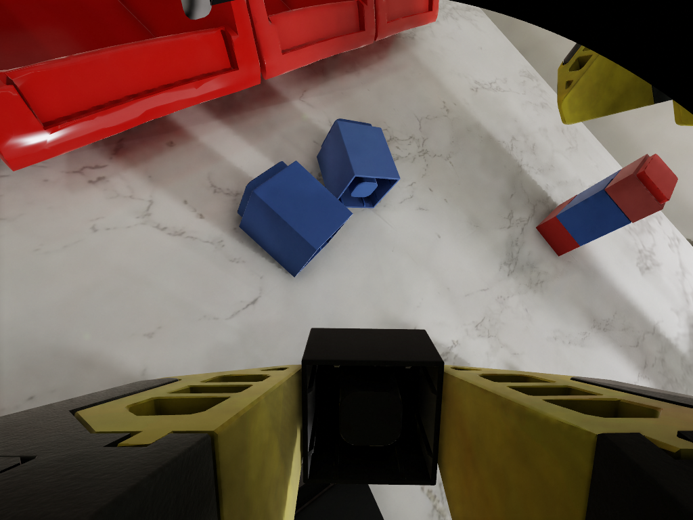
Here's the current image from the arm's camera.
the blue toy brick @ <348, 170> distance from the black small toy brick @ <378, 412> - 13.6 cm
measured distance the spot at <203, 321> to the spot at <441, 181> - 20.2 cm
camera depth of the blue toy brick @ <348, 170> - 18.6 cm
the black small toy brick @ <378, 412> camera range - 7.9 cm
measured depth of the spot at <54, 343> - 12.1 cm
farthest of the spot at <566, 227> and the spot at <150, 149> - The spot at <566, 227>
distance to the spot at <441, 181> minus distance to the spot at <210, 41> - 10.8 cm
